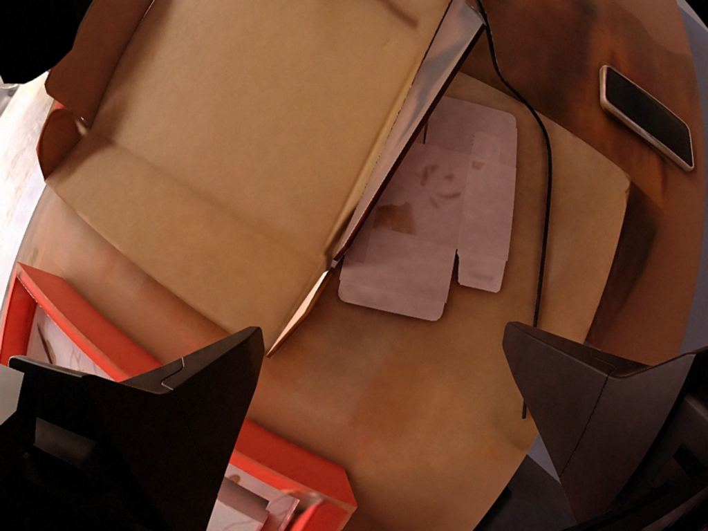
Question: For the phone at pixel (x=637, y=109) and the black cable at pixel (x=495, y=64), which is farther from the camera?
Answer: the phone

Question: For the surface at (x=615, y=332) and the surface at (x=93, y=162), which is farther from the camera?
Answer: the surface at (x=93, y=162)

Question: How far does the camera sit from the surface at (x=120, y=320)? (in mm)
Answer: roughly 252 mm

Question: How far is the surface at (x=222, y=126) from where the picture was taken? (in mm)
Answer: roughly 247 mm

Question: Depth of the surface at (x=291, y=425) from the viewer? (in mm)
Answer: roughly 231 mm

